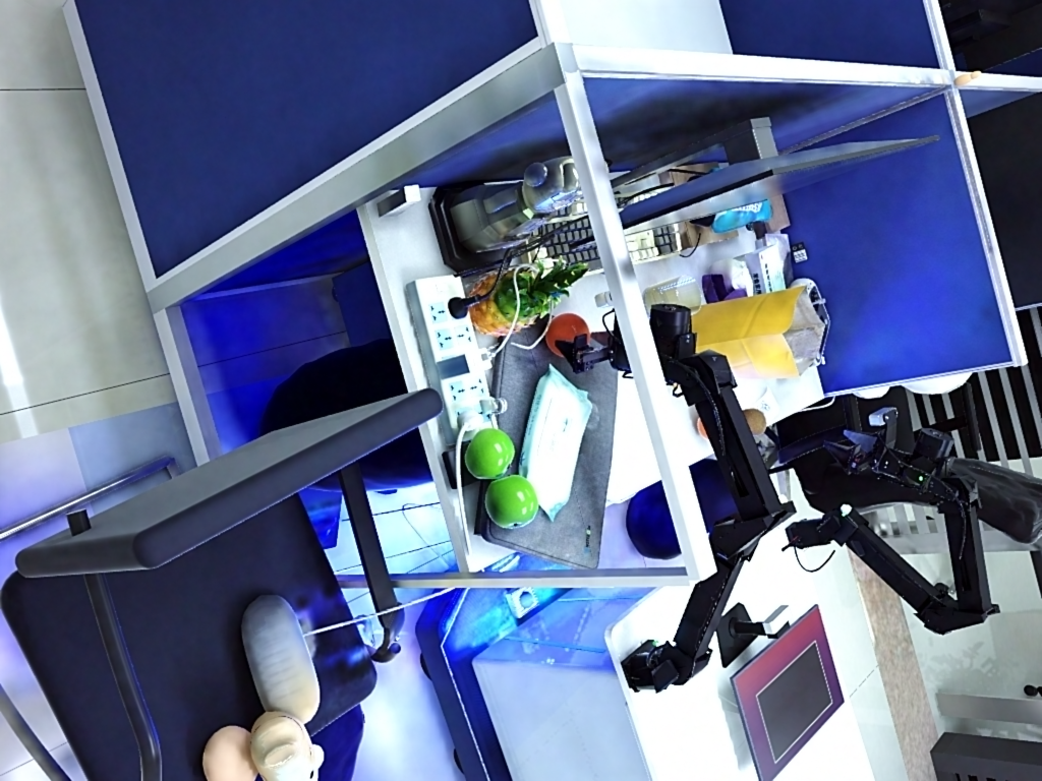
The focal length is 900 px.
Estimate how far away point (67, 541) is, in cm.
106.8
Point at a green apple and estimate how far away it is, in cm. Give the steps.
Position in the image: (517, 503)
Opposite edges: (485, 501), (538, 501)
Size in the image = 538 - 485 = 53 px
Actual size: about 7.8 cm
Distance = focal length * actual size / size in the image = 900 * 7.8 / 53 = 132.5 cm
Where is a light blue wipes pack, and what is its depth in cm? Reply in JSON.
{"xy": [563, 425], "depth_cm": 147.6}
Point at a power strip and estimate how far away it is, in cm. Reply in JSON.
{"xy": [450, 337], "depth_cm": 138.8}
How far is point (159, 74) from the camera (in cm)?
163.6
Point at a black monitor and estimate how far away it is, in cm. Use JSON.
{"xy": [765, 167], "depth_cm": 122.7}
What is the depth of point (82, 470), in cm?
173.0
